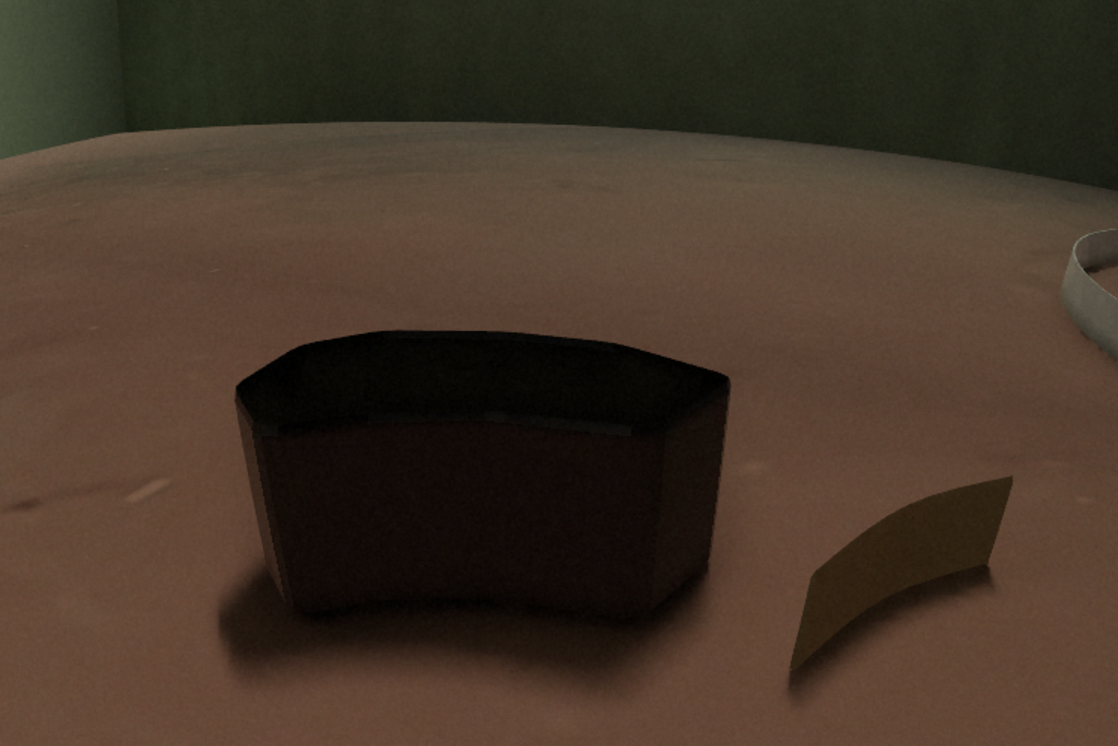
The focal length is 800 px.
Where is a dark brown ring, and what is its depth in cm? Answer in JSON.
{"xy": [368, 448], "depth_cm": 8.0}
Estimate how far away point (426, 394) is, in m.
0.105
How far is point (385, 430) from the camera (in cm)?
8.0
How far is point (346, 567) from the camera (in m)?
0.085
